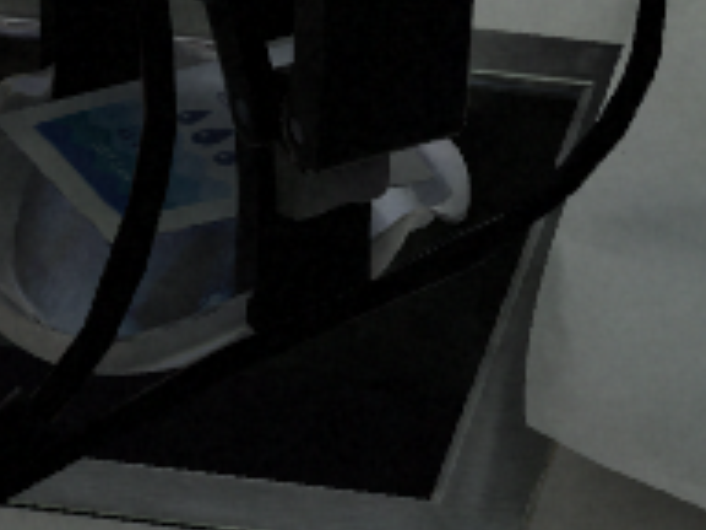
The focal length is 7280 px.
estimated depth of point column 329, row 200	1.17 meters
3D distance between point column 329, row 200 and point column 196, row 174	0.04 meters
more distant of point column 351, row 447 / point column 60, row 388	point column 351, row 447
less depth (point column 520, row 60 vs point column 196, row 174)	point column 196, row 174
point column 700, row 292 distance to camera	1.35 meters
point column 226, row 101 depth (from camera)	1.22 meters
